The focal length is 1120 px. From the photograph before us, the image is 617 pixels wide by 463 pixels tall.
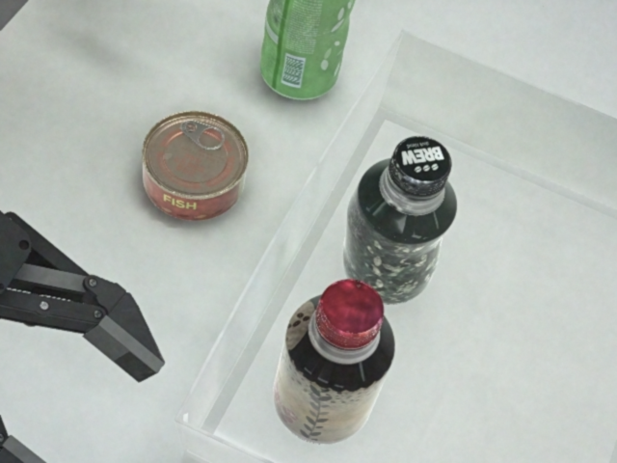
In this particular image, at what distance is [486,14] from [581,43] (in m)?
0.083

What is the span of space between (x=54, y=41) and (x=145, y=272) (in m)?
0.218

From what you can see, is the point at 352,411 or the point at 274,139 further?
the point at 274,139

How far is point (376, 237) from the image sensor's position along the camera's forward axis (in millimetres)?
706

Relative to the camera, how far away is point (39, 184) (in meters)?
0.798

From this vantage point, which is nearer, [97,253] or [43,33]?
[97,253]

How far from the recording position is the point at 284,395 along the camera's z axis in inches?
26.91

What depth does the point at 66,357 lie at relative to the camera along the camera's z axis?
73.1cm

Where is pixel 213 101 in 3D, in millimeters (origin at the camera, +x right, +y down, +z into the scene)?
(-73, -99, 857)

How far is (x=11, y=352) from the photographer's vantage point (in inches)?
28.65

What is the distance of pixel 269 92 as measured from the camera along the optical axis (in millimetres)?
868

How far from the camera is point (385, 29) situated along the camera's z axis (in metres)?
0.918

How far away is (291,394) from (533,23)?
43.4cm

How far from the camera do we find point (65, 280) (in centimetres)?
52.5

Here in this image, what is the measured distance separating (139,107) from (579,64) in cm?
36.5

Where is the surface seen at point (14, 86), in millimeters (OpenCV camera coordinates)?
(-221, -109, 841)

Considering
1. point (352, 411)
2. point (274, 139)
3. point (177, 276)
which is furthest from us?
point (274, 139)
